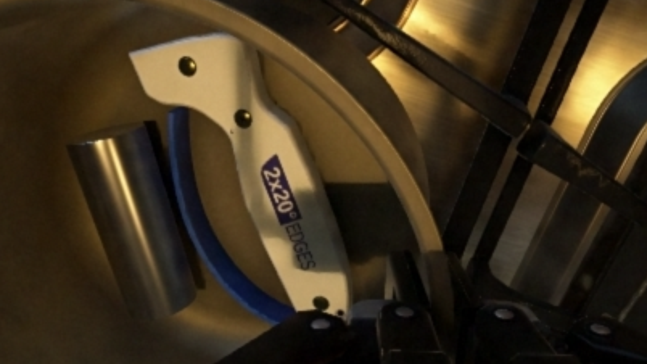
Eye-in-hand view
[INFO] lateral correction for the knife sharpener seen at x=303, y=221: left
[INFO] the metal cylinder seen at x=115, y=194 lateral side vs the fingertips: left
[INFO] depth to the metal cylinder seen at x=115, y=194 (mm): 220
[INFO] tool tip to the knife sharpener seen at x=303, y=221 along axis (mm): 64
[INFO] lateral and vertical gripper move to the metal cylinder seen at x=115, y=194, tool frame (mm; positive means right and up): (-108, 11)
